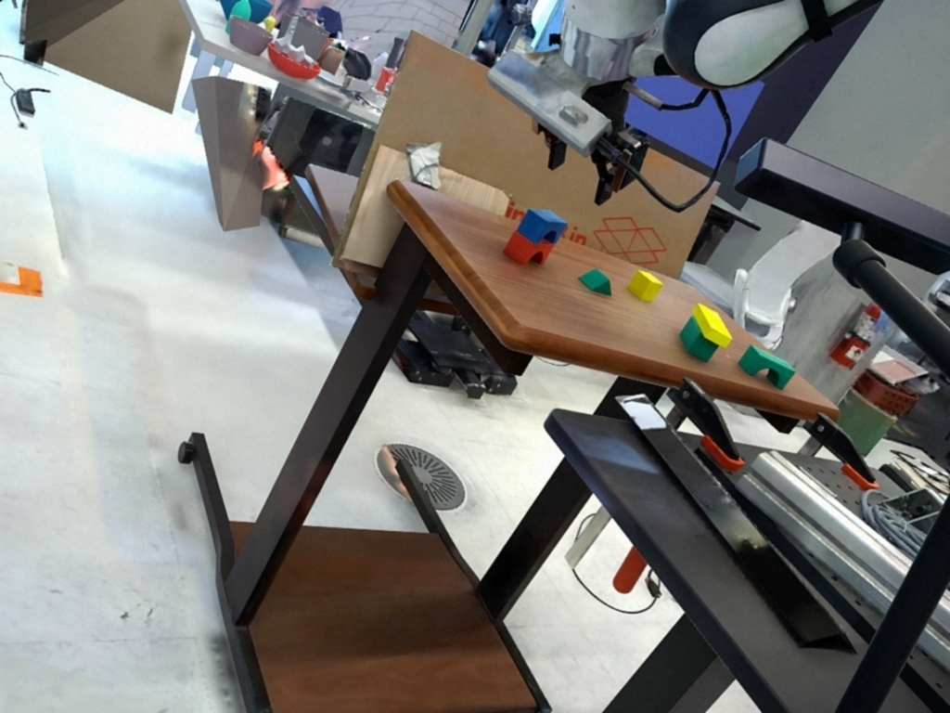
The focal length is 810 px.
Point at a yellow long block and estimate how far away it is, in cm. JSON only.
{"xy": [716, 329], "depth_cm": 94.2}
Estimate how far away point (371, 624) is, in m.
1.343
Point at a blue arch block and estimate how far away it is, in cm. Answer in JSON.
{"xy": [538, 228], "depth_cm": 91.5}
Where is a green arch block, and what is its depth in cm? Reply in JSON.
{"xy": [782, 376], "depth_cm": 103.1}
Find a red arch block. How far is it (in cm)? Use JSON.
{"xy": [519, 252], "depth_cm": 93.1}
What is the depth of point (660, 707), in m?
0.870
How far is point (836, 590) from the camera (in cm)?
64.1
